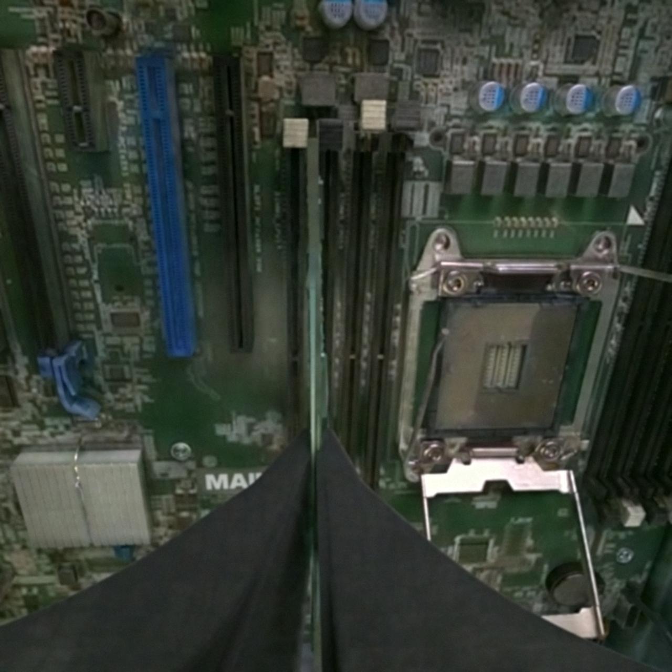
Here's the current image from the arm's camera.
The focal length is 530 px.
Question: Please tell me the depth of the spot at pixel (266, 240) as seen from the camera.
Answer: 6.8 inches

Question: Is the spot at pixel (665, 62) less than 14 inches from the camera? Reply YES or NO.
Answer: YES

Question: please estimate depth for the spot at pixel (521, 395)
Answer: 7.9 inches

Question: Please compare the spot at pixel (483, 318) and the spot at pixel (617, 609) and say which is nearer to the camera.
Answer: the spot at pixel (483, 318)

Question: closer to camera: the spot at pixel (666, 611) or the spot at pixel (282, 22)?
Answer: the spot at pixel (282, 22)

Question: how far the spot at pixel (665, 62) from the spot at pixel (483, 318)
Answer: 3.7 inches

